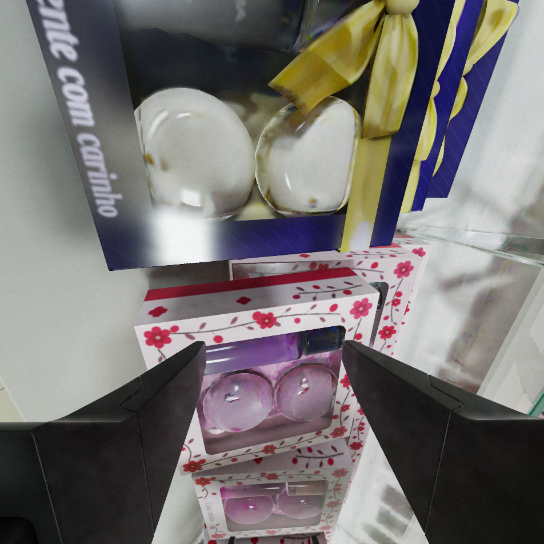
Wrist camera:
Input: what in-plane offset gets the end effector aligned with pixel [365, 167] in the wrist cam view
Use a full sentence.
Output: To center pixel [365, 167] on the tool axis, the gripper moves 4.9 cm right and 8.4 cm up.
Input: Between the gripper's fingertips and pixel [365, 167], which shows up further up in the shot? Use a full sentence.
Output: Pixel [365, 167] is further up in the shot.
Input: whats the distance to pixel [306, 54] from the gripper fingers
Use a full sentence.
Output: From the end effector fingertips to pixel [306, 54] it is 12.3 cm.
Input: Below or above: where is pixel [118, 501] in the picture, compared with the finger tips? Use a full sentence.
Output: Pixel [118, 501] appears below the finger tips in the picture.
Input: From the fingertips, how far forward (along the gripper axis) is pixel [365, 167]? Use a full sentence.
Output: The fingertips would draw level with pixel [365, 167] after a forward move of 3.9 cm.
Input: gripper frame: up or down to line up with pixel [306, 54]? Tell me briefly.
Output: Move the gripper up.
